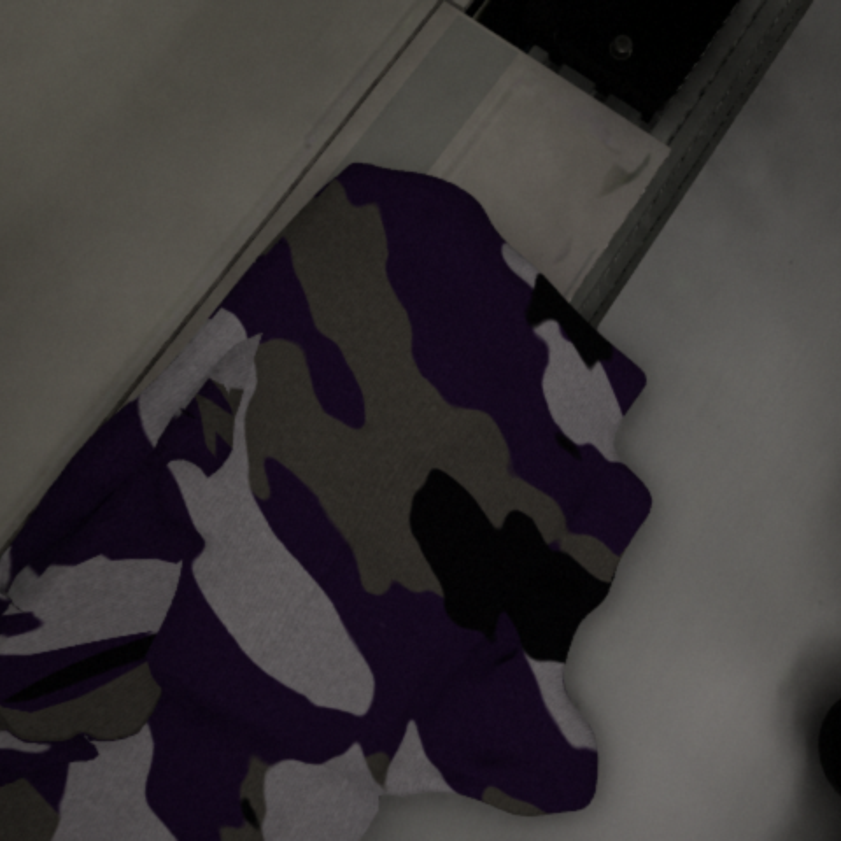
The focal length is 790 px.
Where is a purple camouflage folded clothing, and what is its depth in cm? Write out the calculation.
Position in the image: (293, 600)
Opposite edges: (40, 501), (651, 501)
Apparent size = 651 - 40 = 611 px
True size ~ 24.6 cm
Depth = focal length * true size / apparent size = 790 * 24.6 / 611 = 31.8 cm
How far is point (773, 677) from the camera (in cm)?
37.9
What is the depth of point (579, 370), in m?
0.35
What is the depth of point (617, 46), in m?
0.39
